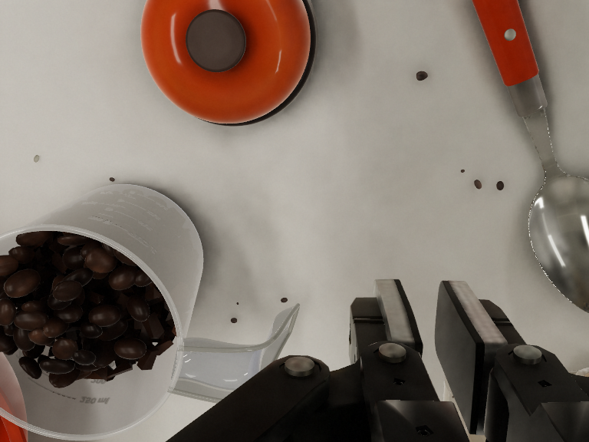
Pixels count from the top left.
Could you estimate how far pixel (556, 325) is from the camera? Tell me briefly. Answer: The depth of pixel (556, 325) is 11.7 inches.
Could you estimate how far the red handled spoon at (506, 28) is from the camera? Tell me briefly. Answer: The depth of the red handled spoon at (506, 28) is 9.6 inches.
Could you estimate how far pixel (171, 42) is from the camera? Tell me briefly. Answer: The depth of pixel (171, 42) is 8.9 inches.
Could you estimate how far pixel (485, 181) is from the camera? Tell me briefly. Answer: The depth of pixel (485, 181) is 10.9 inches.
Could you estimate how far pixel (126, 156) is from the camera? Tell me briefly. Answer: The depth of pixel (126, 156) is 11.0 inches.
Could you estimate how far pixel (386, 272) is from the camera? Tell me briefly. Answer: The depth of pixel (386, 272) is 11.5 inches.
